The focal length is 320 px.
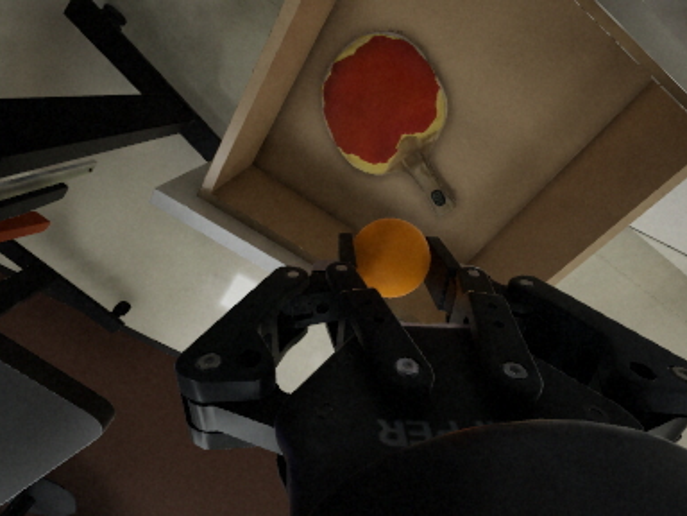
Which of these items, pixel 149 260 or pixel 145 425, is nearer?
pixel 149 260

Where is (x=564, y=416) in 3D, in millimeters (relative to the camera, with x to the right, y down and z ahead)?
(49, 36, 74)

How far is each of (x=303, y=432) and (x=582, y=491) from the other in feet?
0.154

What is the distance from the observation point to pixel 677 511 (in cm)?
3.3

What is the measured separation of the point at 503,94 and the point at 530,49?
52 millimetres

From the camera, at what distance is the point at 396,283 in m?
0.147

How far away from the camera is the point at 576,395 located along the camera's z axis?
0.080 m

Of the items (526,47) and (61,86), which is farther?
(61,86)

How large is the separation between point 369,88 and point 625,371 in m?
0.410

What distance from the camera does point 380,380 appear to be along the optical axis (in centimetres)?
7.7

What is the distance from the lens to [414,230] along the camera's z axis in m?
0.152

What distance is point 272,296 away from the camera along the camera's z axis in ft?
0.343

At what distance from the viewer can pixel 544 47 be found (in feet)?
1.289

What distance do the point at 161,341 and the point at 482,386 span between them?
149.6 cm

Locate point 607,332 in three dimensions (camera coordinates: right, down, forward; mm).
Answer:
(79, 22, 99)

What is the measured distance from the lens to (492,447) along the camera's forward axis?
4.0 centimetres

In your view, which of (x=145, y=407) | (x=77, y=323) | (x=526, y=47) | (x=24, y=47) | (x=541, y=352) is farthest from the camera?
(x=145, y=407)
